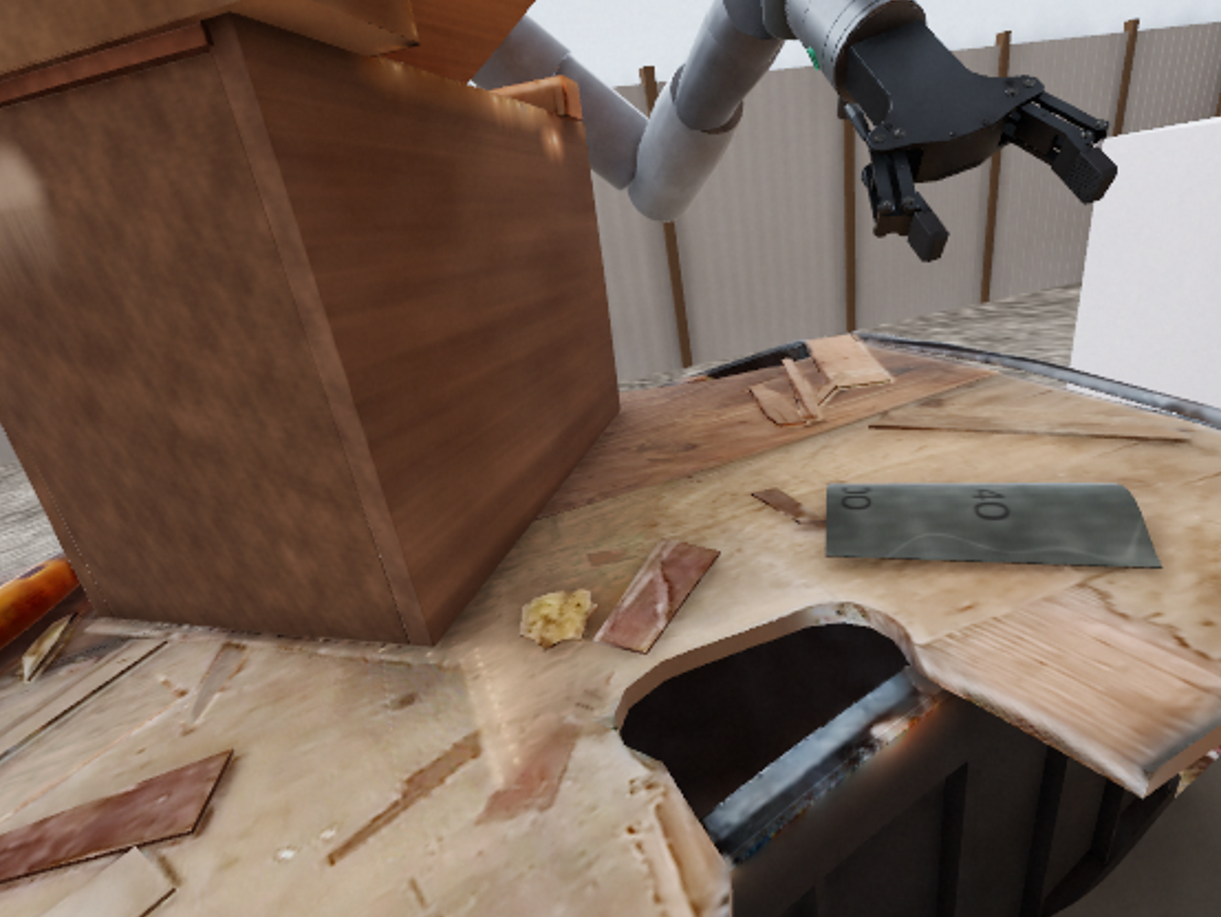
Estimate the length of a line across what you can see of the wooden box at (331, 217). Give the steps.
Actual span ≈ 31.3 cm
Edge pixels: (0, 421), (563, 76)
Apparent span = √((563 − 0)² + (421 − 76)²) = 660 px
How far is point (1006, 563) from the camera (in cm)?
21.6
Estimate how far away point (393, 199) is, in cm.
20.9
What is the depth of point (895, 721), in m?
0.18
